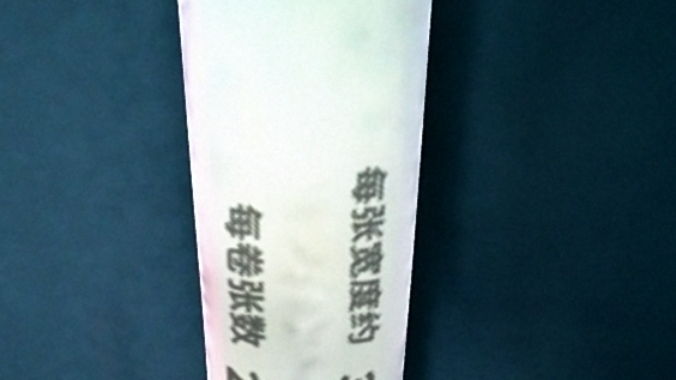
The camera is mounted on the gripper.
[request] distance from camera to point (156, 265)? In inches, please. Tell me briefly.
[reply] The distance between the lens and point (156, 265) is 7.7 in.
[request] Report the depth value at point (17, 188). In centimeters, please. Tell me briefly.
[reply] Along the camera's viewing axis, point (17, 188) is 18.5 cm out.
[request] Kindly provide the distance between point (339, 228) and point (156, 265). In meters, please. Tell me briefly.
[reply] The distance separating point (339, 228) and point (156, 265) is roughly 0.062 m.
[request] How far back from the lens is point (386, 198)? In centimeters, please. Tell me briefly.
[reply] Point (386, 198) sits 15.2 cm from the camera.
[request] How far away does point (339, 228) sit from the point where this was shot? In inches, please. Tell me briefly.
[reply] Seen from the camera, point (339, 228) lies at a depth of 5.9 in.
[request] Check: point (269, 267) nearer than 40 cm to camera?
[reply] Yes.
